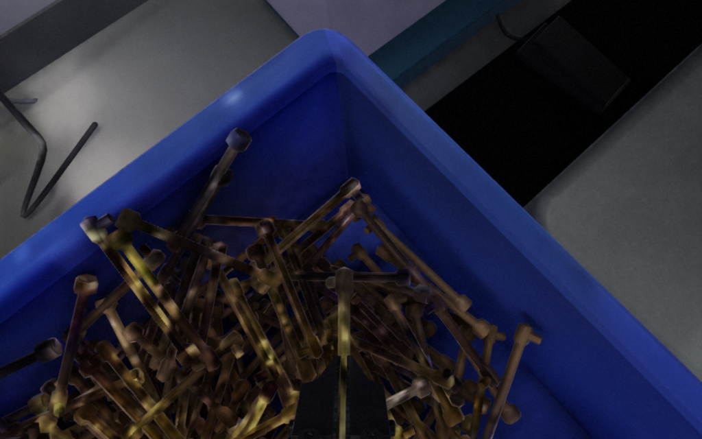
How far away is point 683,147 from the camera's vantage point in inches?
23.60

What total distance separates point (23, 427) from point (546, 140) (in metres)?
0.916

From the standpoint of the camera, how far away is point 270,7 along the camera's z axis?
101.5 centimetres

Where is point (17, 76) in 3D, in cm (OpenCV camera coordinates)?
(-76.5, -32.8, 99.0)

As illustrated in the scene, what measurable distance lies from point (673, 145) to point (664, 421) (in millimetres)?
541

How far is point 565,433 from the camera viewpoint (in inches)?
11.88

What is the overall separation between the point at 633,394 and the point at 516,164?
729 millimetres

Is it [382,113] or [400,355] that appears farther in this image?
[400,355]

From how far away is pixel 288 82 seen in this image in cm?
23.4

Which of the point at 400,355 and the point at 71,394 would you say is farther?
the point at 71,394

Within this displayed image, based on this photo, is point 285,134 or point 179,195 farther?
point 285,134

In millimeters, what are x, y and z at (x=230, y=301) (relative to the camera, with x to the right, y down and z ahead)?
(-70, 48, 251)

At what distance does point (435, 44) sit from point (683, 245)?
583 millimetres

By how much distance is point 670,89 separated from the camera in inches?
24.60

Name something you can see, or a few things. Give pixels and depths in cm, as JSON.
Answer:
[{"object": "mottled knobbed rod", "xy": [94, 229], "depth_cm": 19.5}]

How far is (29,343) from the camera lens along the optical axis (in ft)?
0.777

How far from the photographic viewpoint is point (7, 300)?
210 millimetres

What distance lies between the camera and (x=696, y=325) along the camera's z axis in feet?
1.761
